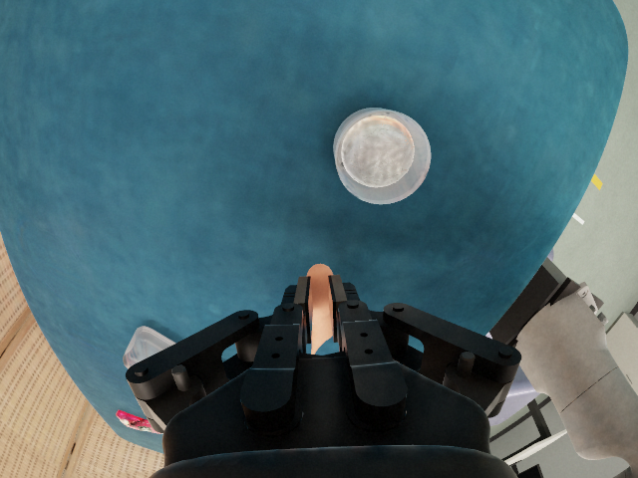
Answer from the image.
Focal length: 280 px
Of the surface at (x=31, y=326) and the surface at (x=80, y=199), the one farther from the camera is the surface at (x=31, y=326).
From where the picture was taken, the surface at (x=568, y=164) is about 20 centimeters away.
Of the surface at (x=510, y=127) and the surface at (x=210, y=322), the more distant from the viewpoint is the surface at (x=210, y=322).
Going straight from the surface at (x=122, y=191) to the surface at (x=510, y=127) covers 34 centimeters.
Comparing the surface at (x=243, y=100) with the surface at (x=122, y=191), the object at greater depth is the surface at (x=122, y=191).
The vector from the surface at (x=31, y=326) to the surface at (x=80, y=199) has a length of 74 centimeters.
